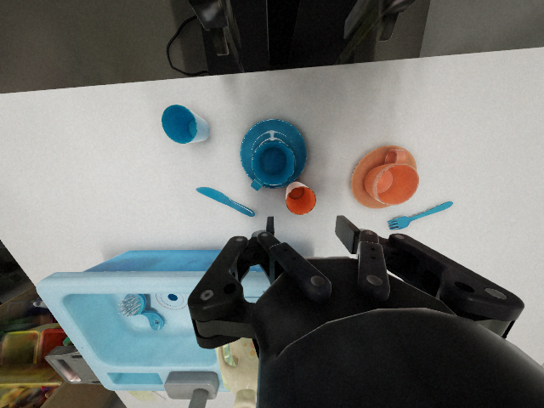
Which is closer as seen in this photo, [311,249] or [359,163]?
[359,163]

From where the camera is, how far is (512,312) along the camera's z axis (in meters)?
0.06

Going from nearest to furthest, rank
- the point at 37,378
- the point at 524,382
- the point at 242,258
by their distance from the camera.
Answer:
the point at 524,382 → the point at 242,258 → the point at 37,378

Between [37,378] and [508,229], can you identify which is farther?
[37,378]

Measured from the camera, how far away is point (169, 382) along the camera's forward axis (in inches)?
10.05

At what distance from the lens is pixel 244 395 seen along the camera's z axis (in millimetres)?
132

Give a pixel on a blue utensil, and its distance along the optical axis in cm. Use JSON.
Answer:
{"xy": [136, 304], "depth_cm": 27.4}

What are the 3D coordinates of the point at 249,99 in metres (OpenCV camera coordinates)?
(-0.031, -0.145, 0.221)

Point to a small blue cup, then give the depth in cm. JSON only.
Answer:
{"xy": [177, 121], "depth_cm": 20.4}

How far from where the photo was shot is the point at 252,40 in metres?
0.55

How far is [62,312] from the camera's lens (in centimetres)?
22.1

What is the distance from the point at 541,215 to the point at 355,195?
337 mm

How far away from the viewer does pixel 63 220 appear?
28.5 centimetres

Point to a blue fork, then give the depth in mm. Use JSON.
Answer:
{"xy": [401, 221], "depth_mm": 273}

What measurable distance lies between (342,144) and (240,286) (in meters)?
0.24

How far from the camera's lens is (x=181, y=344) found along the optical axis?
0.30 meters

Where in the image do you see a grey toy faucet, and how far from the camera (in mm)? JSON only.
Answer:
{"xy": [187, 383], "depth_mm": 254}

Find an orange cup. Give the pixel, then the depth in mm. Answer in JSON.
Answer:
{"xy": [299, 200], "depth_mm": 261}

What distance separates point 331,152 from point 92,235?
452mm

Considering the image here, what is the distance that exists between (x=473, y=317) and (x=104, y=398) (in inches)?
54.77

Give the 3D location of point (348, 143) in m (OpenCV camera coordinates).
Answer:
(0.116, -0.092, 0.239)

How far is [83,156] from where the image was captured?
248 mm
